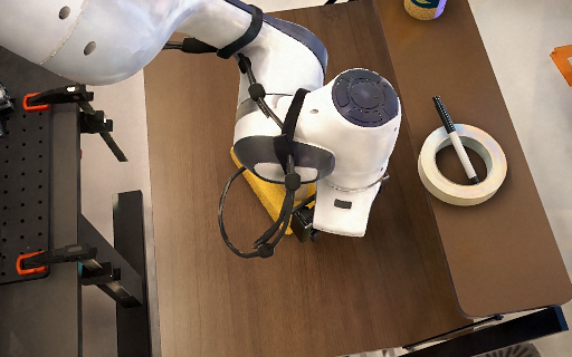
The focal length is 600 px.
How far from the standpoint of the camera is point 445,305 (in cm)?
86.9

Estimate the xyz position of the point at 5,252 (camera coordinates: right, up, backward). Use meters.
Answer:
(-0.394, -0.104, -0.837)

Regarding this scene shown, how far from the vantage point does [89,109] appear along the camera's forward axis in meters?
0.967

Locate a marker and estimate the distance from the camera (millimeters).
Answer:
(453, 136), 804 millimeters

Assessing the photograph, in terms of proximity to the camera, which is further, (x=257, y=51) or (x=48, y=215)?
(x=48, y=215)

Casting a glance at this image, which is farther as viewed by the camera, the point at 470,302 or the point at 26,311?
the point at 26,311

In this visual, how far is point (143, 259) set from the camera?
156.2 centimetres

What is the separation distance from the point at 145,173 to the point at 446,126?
114.2 centimetres

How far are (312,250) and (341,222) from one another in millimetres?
218

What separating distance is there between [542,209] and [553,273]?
89 mm

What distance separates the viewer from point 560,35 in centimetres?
194.6

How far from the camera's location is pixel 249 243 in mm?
916

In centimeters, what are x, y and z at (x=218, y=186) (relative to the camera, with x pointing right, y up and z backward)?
(-10.8, -1.3, -95.8)

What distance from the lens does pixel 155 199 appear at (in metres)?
0.951

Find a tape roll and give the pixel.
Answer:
[488,148]

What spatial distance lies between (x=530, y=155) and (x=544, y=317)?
1.121 meters

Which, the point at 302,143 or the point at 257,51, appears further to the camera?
the point at 257,51

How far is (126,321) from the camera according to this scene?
1.495m

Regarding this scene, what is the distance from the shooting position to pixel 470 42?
0.914 m
